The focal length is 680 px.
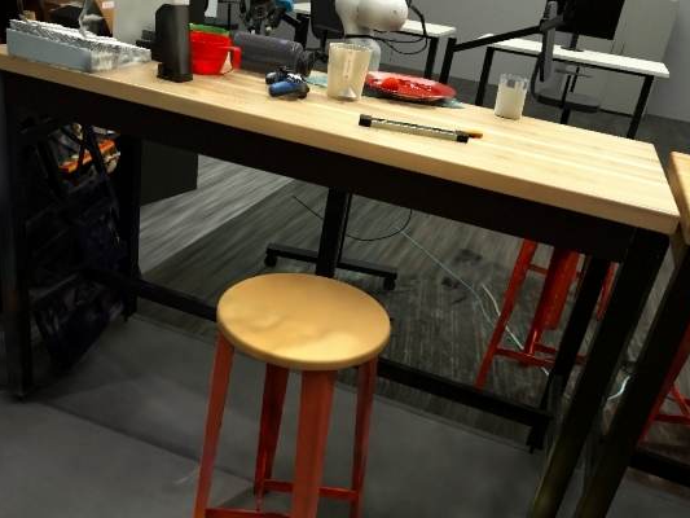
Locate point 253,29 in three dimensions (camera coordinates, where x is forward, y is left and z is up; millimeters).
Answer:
(1915, 261, 653)

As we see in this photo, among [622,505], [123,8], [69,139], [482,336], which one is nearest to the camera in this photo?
[123,8]

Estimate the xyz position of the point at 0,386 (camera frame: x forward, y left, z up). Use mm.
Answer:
(1983, 1022, -379)

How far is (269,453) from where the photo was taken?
1690 millimetres

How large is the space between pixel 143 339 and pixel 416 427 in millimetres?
969

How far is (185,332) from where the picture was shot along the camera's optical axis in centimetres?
238.0

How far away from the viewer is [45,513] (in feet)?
5.237

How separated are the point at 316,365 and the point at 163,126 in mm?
635

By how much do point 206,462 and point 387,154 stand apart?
731 millimetres

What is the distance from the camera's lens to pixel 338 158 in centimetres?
133.5

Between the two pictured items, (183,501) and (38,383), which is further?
(38,383)

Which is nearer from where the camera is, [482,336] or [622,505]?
[622,505]

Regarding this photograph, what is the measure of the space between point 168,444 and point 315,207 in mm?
1994

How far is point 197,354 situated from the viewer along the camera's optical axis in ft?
7.465

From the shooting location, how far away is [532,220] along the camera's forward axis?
1.256 m

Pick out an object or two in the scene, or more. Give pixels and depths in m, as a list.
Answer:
- black upright block (179, 69): 1.470 m
- stool (556, 267): 2.300 m
- long narrow bar (418, 128): 1.379 m
- white papers (113, 48): 1.486 m
- red plate (417, 86): 1.821 m
- paper tray (77, 58): 1.431 m

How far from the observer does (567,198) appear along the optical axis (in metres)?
1.211

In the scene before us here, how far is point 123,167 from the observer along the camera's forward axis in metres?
2.139
